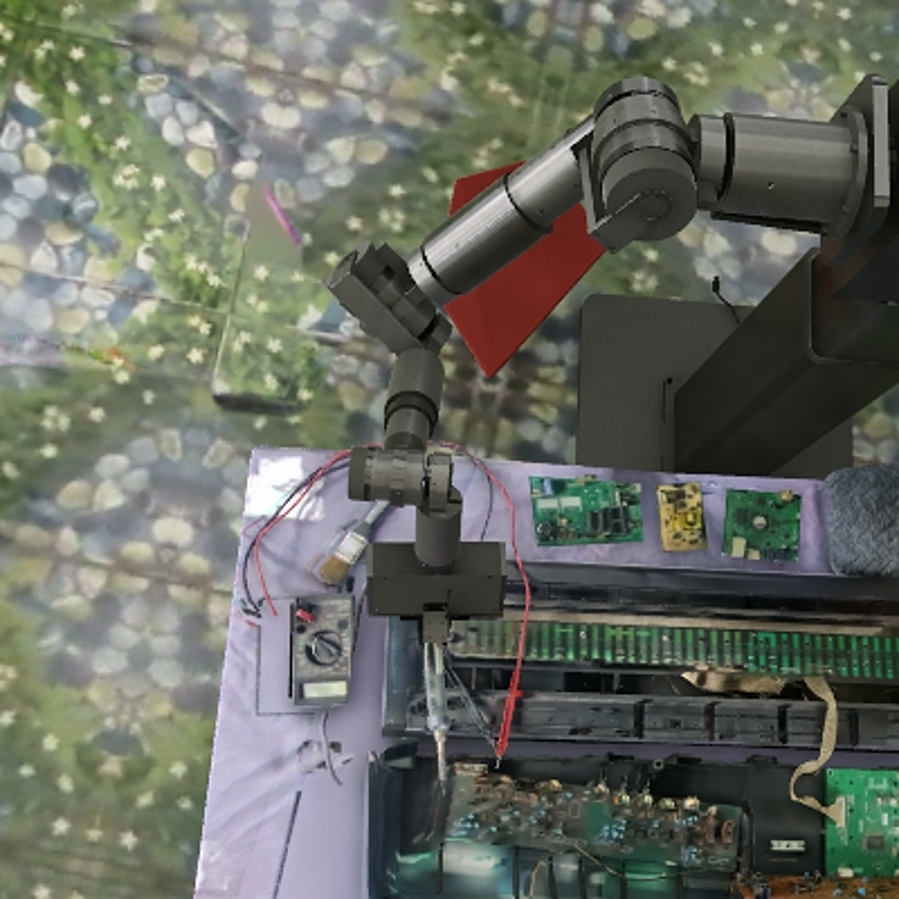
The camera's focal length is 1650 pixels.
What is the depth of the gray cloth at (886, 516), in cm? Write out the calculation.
Real size: about 14.9 cm
Edges: (882, 463), (891, 577)
Size in the image = sqrt((891 - 882)^2 + (577 - 463)^2) = 114 px
Distance from the camera = focal length * real size / size in the image = 1650 * 14.9 / 114 = 215.7 cm
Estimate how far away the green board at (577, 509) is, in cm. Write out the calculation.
Real size: about 13.9 cm
Edges: (532, 512), (640, 507)
Size in the image = sqrt((640 - 532)^2 + (512 - 507)^2) = 108 px
Distance from the camera = focal length * real size / size in the image = 1650 * 13.9 / 108 = 212.4 cm
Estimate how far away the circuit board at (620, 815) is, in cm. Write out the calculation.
Real size: about 35.2 cm
Edges: (451, 796), (738, 829)
Size in the image = sqrt((738 - 451)^2 + (829 - 796)^2) = 289 px
Distance from the camera = focal length * real size / size in the image = 1650 * 35.2 / 289 = 201.0 cm
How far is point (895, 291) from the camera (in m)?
1.838
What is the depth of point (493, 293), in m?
2.503
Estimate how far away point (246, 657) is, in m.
1.997
